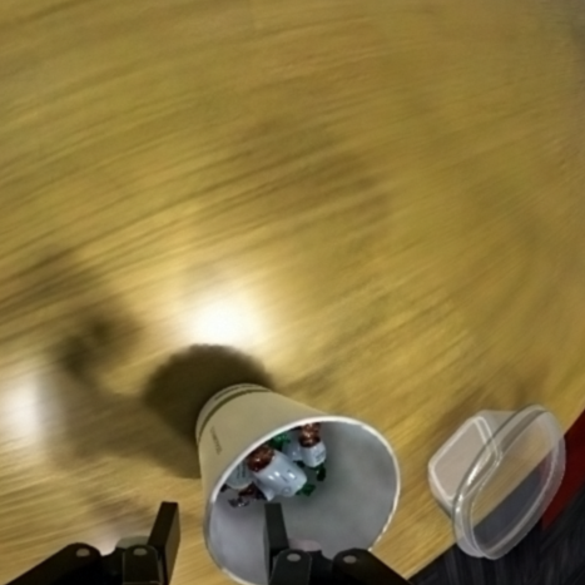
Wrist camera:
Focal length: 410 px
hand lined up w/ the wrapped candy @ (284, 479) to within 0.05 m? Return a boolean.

true

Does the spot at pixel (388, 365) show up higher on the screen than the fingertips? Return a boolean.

true

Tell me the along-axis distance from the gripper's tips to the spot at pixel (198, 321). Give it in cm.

8 cm

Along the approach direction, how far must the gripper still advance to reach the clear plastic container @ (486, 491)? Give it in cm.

13 cm

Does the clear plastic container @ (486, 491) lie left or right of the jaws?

right

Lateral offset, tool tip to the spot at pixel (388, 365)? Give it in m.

right by 0.12 m

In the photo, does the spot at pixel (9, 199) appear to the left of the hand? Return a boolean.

true

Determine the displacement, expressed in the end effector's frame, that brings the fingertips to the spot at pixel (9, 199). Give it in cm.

left by 13 cm, up by 16 cm, forward by 5 cm

